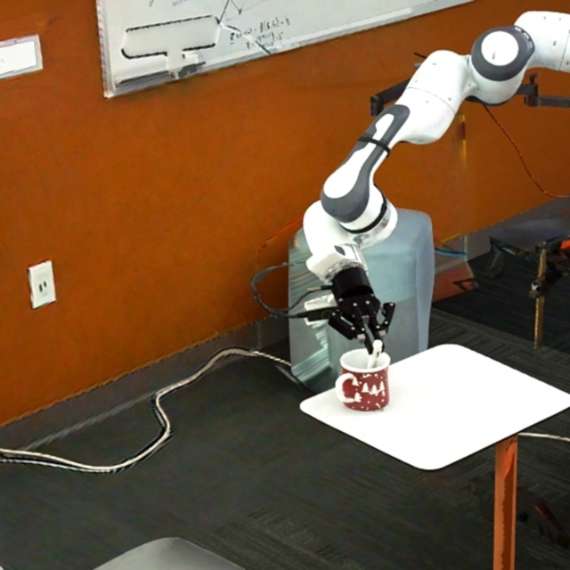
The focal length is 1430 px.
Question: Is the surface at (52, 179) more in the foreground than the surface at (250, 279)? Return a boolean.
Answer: True

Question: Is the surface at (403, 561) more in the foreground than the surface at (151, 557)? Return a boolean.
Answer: False

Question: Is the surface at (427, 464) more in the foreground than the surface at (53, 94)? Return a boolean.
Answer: True

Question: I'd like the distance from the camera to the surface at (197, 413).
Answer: It's about 4.08 m away.

